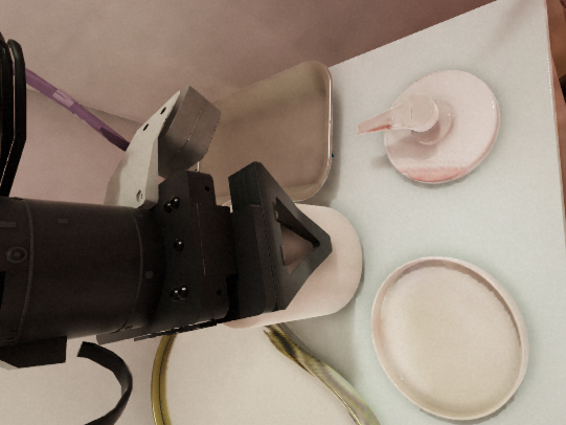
The spot at pixel (473,359) sits 7.6 inches from the camera.
The depth of the spot at pixel (501,52) is 7.9 inches.
Looking through the camera, the spot at pixel (330,354) is about 10.5 inches away.
In this photo, of the spot at pixel (26,339) and the spot at pixel (129,29), the more distant one is the spot at pixel (129,29).
